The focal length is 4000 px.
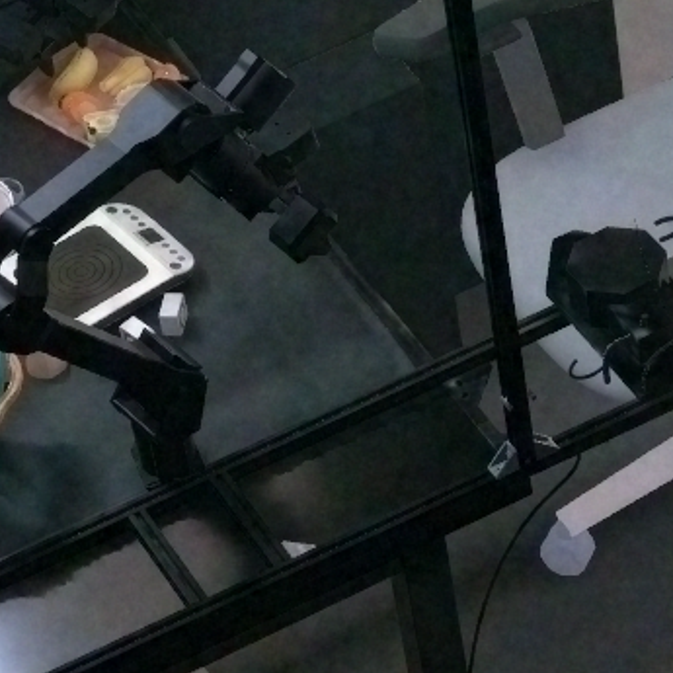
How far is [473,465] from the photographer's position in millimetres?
4072

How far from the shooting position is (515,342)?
3.922 metres

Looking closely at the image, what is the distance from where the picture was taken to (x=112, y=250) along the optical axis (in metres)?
4.329

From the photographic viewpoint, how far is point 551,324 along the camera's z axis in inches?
164.77

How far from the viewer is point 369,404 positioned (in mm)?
4127

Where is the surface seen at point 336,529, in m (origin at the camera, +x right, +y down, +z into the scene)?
(0.000, 0.195, 4.032)

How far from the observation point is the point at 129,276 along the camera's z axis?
4296mm

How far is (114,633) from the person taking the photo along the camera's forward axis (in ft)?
13.025

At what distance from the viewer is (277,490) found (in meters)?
4.083

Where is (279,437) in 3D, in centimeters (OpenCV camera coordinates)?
(-5.8, 10.4, 411.4)

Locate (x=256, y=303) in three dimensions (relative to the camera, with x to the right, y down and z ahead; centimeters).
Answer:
(-8.6, -3.6, 428.8)

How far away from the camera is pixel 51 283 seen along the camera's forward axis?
169.44 inches
